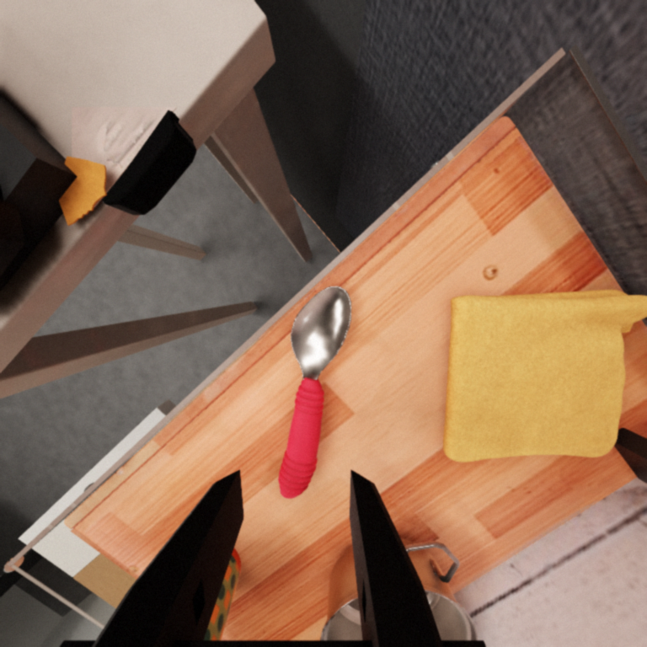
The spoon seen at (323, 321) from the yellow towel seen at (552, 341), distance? about 13.4 cm
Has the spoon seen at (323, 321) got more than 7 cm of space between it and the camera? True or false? true
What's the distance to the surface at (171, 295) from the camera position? about 86.2 cm
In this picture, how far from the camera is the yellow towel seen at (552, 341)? about 11.7 cm
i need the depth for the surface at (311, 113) about 28.2 cm
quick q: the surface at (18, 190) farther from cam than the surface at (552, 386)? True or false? false
